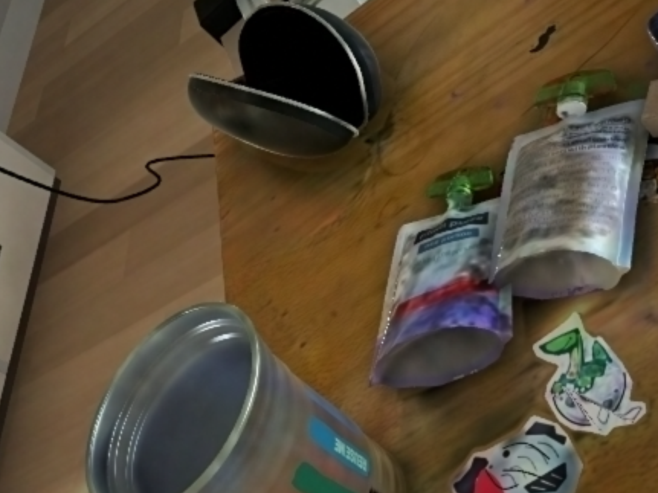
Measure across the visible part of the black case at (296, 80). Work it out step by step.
True span ≈ 10.2 cm
Opposite edges: (239, 138), (351, 26)
Span in the image = √((351 - 239)² + (138 - 26)²) = 158 px
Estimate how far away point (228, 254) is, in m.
0.692
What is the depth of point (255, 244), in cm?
67.8
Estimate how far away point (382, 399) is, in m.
0.530
